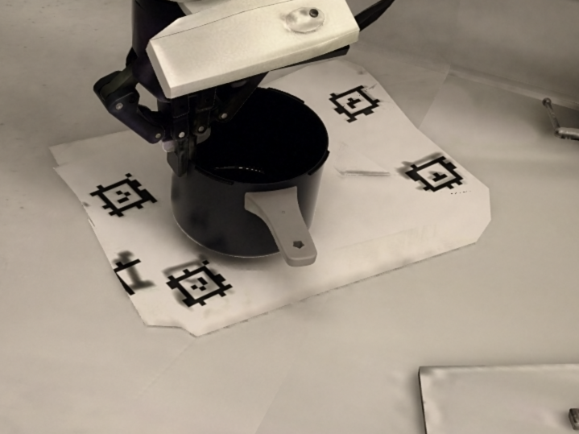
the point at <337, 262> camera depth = 1.43 metres
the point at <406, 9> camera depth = 1.61 metres
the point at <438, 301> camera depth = 1.41 metres
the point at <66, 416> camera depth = 1.30 metres
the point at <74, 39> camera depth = 1.63 metres
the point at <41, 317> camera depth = 1.37 metres
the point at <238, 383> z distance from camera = 1.34 metres
